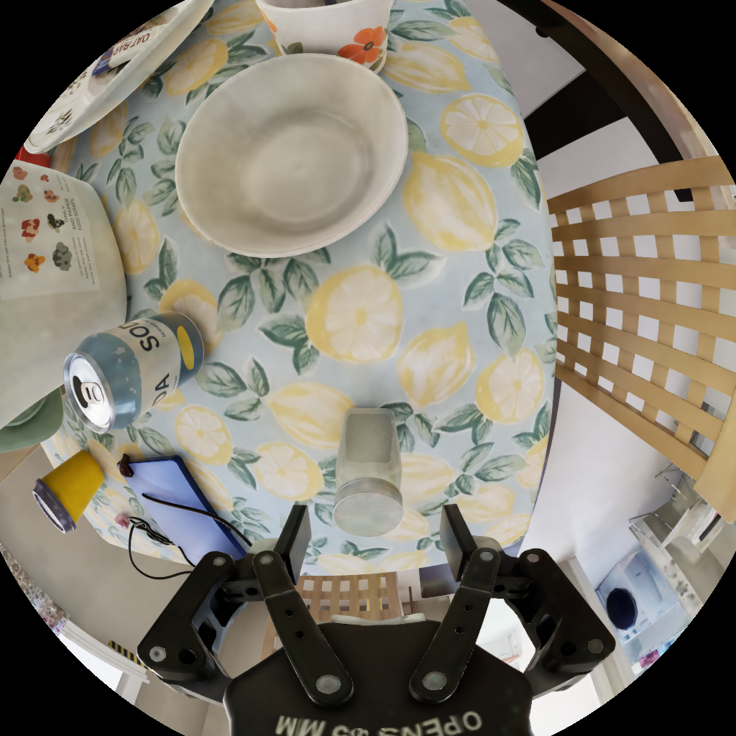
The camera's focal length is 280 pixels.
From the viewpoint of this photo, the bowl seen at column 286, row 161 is 6.6 inches away.
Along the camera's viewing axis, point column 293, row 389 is 9.3 inches out.
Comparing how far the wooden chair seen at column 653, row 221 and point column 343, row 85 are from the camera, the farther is the wooden chair seen at column 653, row 221.
